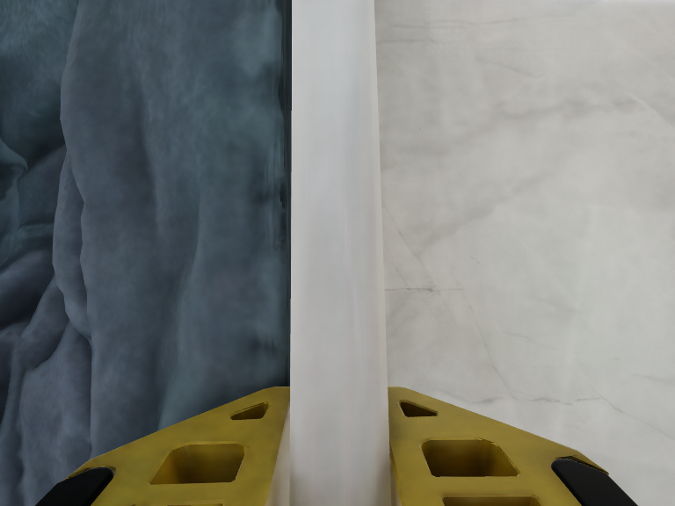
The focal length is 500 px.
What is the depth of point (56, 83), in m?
0.196
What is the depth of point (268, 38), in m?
0.092
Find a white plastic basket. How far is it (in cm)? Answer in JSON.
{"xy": [320, 391], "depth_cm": 6.4}
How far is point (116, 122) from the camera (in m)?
0.122
